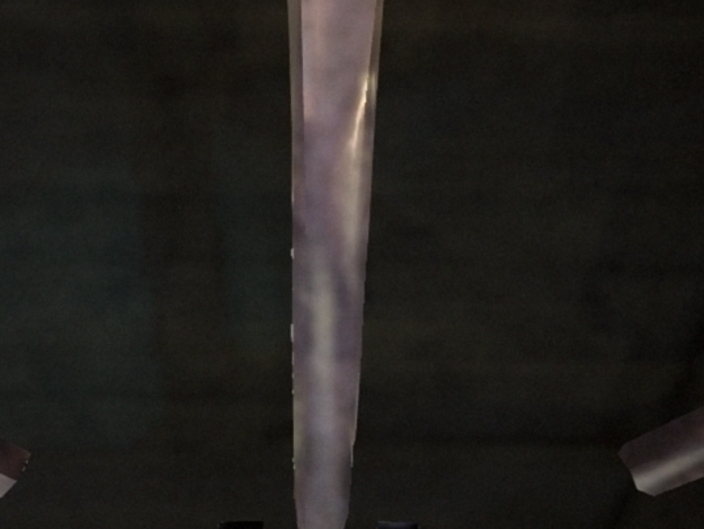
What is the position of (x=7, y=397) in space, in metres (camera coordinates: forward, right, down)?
(0.264, -0.120, 0.046)

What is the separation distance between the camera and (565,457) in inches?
11.96

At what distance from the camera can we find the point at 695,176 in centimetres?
22.8

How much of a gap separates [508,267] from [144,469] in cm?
15.6

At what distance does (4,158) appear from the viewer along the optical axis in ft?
0.68

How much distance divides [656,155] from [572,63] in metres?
0.04

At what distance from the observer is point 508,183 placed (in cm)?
22.4

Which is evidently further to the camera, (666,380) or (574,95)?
(666,380)

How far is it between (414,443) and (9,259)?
0.16 meters

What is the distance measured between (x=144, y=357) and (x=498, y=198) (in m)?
0.13

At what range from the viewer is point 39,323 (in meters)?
0.24

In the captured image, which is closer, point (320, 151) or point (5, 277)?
point (320, 151)

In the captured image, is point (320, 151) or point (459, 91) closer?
point (320, 151)

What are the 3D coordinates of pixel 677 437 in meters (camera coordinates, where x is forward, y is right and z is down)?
(0.097, 0.039, 0.021)

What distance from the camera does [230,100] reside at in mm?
201

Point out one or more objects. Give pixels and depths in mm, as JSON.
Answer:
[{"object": "burner grate", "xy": [336, 88], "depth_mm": 60}]

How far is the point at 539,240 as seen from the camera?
0.24m

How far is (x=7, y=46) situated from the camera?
18.7cm
